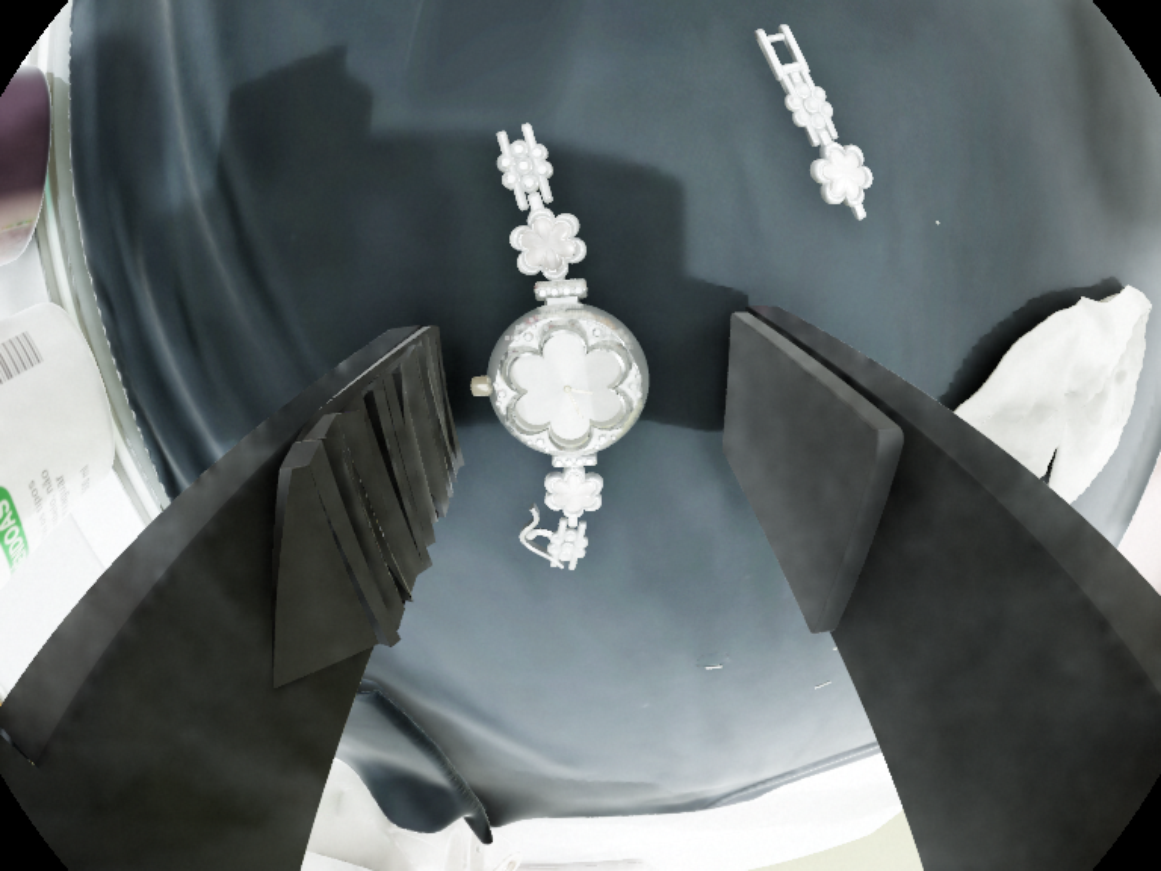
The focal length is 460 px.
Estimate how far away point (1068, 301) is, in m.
0.074
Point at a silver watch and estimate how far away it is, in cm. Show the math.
Location: (575, 410)
Edges: (488, 366), (622, 322)
Size in the image = √((622 - 488)² + (366 - 322)²) = 141 px
Real size ≈ 2.4 cm
Distance = focal length × real size / size in the image = 460 × 2.4 / 141 = 7.8 cm
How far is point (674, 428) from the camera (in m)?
0.093
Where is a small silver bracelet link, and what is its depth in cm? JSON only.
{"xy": [835, 179], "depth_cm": 6.5}
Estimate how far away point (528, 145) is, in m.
0.065
